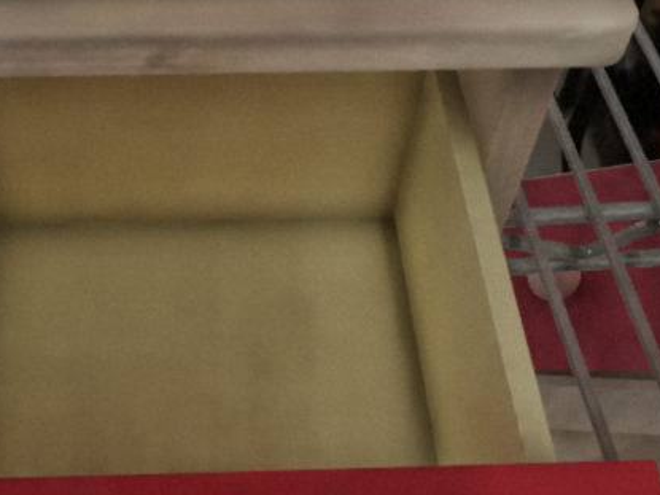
The distance from the camera to the surface at [601, 35] is 17.0 cm.
Looking through the camera, the surface at [261, 32] is about 16.1 cm away.
Along the camera's viewing axis, the surface at [158, 424] is 22.0 cm out.
Measured from the camera, the surface at [450, 198] is 20.7 cm away.
The Euclidean distance from the surface at [450, 198] to the surface at [261, 32] measures 6.3 cm.
